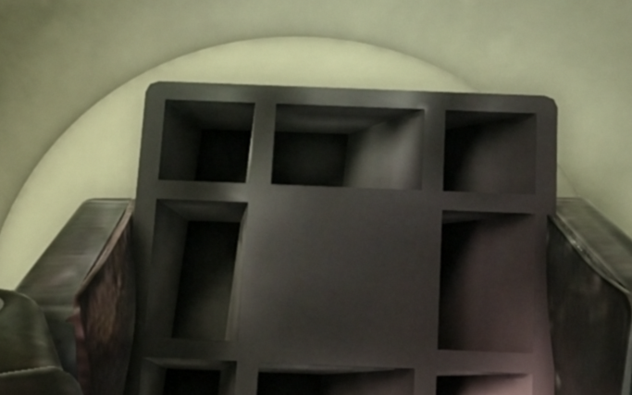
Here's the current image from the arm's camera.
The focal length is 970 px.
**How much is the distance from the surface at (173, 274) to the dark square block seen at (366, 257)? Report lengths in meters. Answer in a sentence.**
Measured point to point, the surface at (173, 274) and the dark square block seen at (366, 257) are 0.027 m apart.

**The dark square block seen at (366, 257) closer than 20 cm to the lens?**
yes

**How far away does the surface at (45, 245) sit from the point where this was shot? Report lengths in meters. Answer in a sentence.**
Measured from the camera, the surface at (45, 245) is 0.138 m away.

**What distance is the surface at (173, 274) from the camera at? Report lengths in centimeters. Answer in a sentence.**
The surface at (173, 274) lies at roughly 12.2 cm from the camera.

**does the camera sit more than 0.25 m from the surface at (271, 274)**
no

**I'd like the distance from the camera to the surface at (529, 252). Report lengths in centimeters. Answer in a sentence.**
The surface at (529, 252) appears at a camera distance of 11.2 cm.

